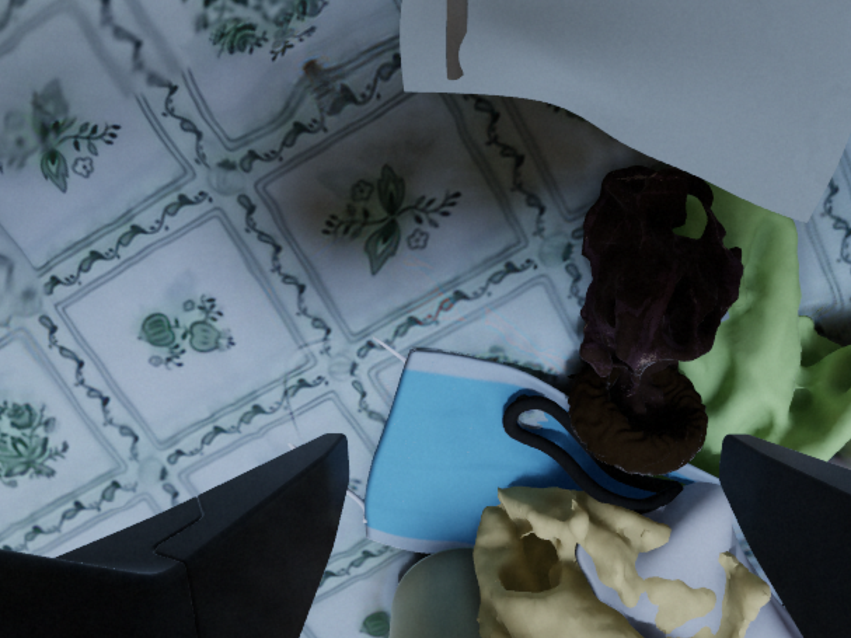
Based on the wrist camera, what up or down move of the end effector aligns it with the face mask located at x=714, y=533 (centimetres)? Digits only. Positive means up. -7.1
How does the arm need to move the fingertips, in the gripper frame, to reach the dark crumpled cloth located at x=638, y=274 (centimetres)? Digits only. Positive means right and up and forward. 4.3, 2.4, 8.3
What's the planar correction from the current tool axis to pixel x=634, y=218 (centimetres)? Digits only. Positive means right and up. 4.4, 4.1
Give the fingertip-relative position of pixel x=2, y=488, gripper frame. [centimetres] Digits only. Use signs: + is right and up and forward. -22.4, -8.0, 11.6
how far do I still have to push forward to be even with the brown hair tie
[centimetres] Digits only. 8.6
